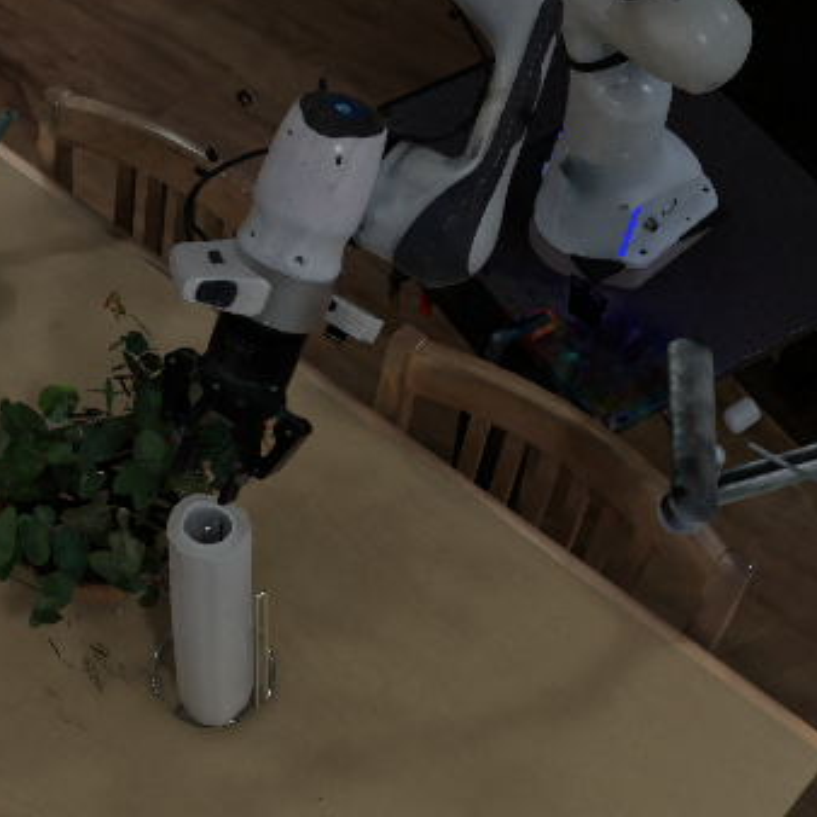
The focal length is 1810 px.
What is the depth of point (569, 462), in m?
1.967
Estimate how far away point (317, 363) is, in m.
2.144
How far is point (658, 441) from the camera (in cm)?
296.4
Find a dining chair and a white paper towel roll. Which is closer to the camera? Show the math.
Dining chair: pixel (416, 361), depth ≈ 200.3 cm
White paper towel roll: pixel (223, 590), depth ≈ 165.3 cm
Compare the depths: 165.3 < 200.3
Closer: white paper towel roll
